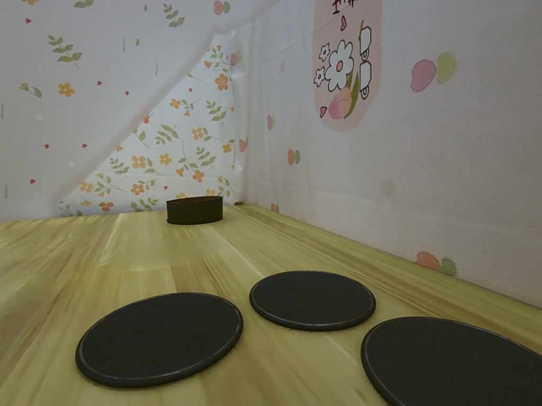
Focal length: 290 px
How far is the dark round coaster holder at (199, 206) beyond the black round coaster at (171, 324) as seen from the camera? I need it in m. Format: JSON
Answer: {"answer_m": 0.358}
Distance, the surface at (200, 177) to the dark round coaster holder at (199, 206)? I need it in m. Format: JSON
Answer: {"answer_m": 0.230}
Find the depth of the surface at (220, 117). I need it in m. Format: JSON
Answer: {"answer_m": 0.784}
How far does the camera sit from the surface at (200, 177)? I need it in m. Format: JSON
Answer: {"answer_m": 0.781}
Which of these two is further from the camera: the surface at (367, 128), the surface at (89, 136)? Format: JSON
Answer: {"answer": "surface at (89, 136)"}
Could you figure out which of the surface at (232, 70) and the surface at (408, 341) is farther away? Format: JSON
Answer: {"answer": "surface at (232, 70)"}
what is distance of the surface at (350, 105) to the camera
I need it in m. Format: JSON
Answer: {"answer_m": 0.442}
How long would a straight line from the surface at (89, 136) to the surface at (350, 105) be? I need it in m. Format: JSON
Answer: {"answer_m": 0.598}
